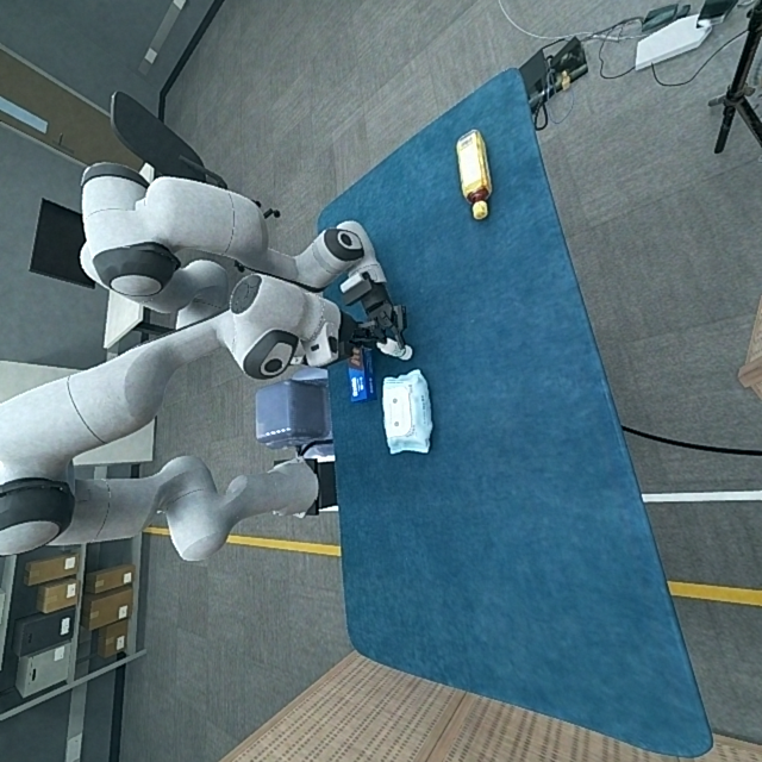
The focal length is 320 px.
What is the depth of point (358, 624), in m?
0.848
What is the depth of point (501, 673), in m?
0.640
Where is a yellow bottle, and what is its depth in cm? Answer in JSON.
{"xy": [475, 181], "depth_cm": 75.6}
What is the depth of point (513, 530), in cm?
66.2
